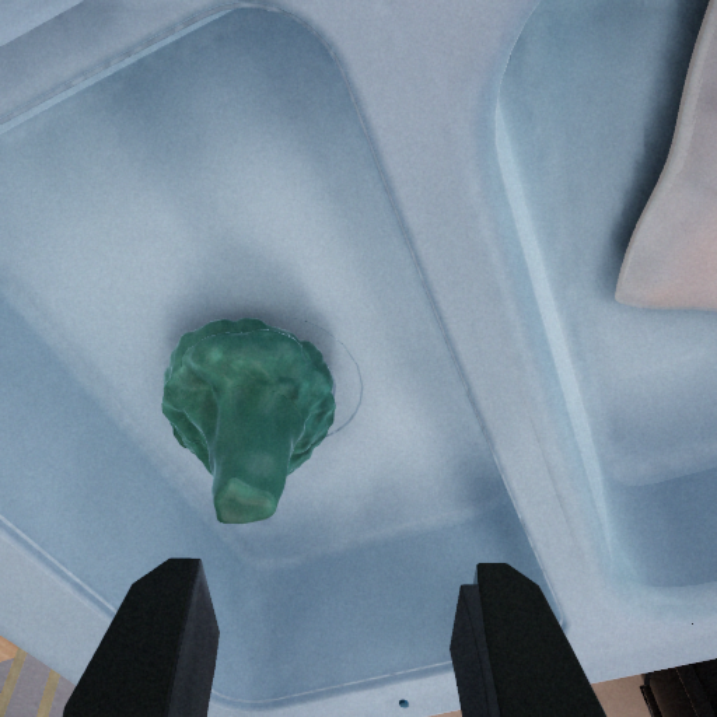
Operator: How far should the end effector advance along its axis to be level with the green broccoli, in m?
Robot: around 0.052 m
Operator: How far apart sideways are the gripper tips and the green broccoli, and in what direction, in m?
Robot: left by 0.018 m
Operator: If you want to line up with the surface at column 460, row 362, is it a left or a right move?
Robot: right
Operator: How far is the surface at column 636, row 681 beyond where the jaws currently end, along the gripper axis, in m?
Robot: around 0.145 m
Operator: Say whether the surface at column 272, row 70 is less than 0.09 m from the pincer tips. Write 1 for yes and 0 for no.
Robot: 0
